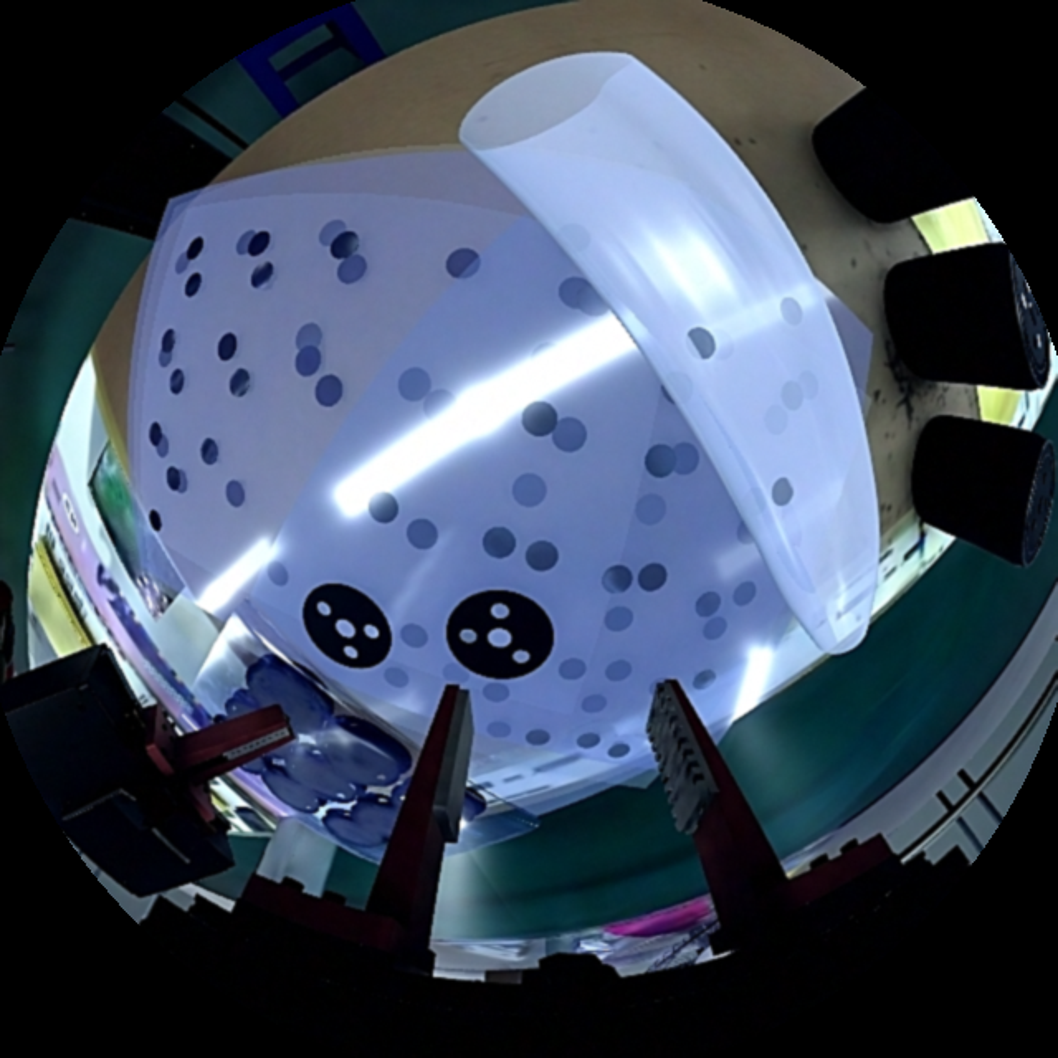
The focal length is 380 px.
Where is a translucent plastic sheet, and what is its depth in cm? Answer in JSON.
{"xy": [260, 328], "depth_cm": 12.0}
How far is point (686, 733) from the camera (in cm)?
8.0
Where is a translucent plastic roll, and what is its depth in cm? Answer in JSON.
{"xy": [771, 433], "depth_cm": 9.9}
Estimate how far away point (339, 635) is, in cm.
16.0
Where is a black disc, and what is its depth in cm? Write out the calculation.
Pixel: (485, 620)
Edge pixels: (446, 634), (553, 634)
Span in the image = 553 - 446 = 107 px
Real span ~ 4.6 cm
Distance = focal length * real span / span in the image = 380 * 4.6 / 107 = 16.3 cm
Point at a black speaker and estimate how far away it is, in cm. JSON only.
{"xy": [943, 476], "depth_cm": 11.5}
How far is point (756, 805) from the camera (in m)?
0.237
